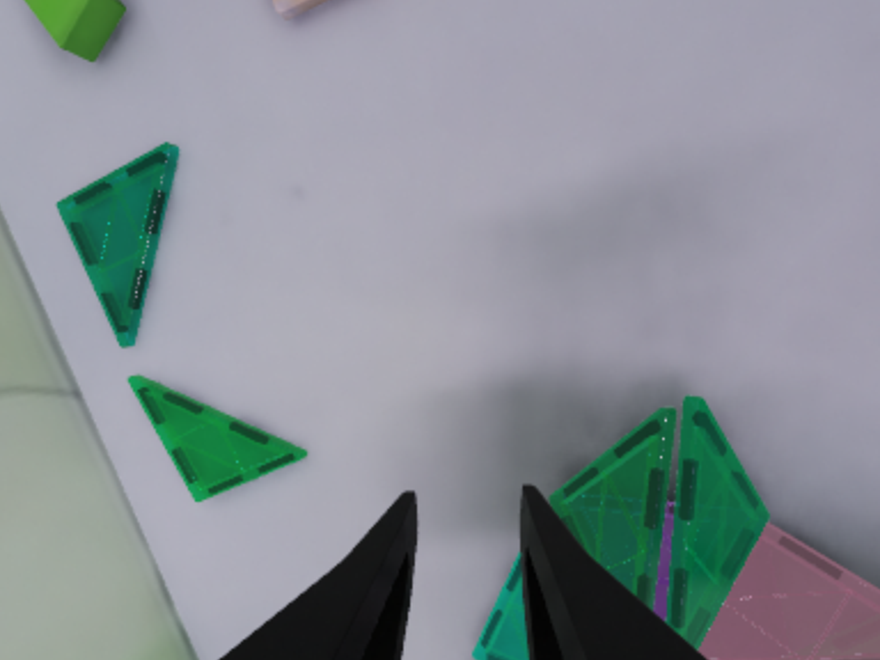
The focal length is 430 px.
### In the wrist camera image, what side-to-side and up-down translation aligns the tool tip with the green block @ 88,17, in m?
left 0.152; up 0.125

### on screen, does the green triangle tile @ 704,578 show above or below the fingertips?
Below.

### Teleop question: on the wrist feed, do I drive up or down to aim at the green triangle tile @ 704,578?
down

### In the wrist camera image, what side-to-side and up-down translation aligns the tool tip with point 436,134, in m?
left 0.014; up 0.085

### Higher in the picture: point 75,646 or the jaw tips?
The jaw tips.

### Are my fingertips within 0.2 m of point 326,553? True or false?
True.

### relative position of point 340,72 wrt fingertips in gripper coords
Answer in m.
left 0.051; up 0.105; forward 0.125

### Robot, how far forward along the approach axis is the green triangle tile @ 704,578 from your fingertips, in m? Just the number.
0.011

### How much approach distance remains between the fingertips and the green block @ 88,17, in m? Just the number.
0.141

